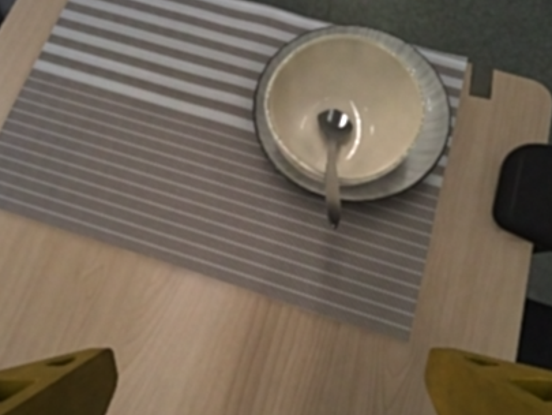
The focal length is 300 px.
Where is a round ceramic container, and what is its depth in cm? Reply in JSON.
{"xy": [330, 78], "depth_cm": 27.2}
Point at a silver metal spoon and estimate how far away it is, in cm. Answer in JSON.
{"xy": [341, 123], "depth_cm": 28.1}
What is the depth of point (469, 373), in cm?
7.3
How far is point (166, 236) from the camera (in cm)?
28.5
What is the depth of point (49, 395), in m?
0.07
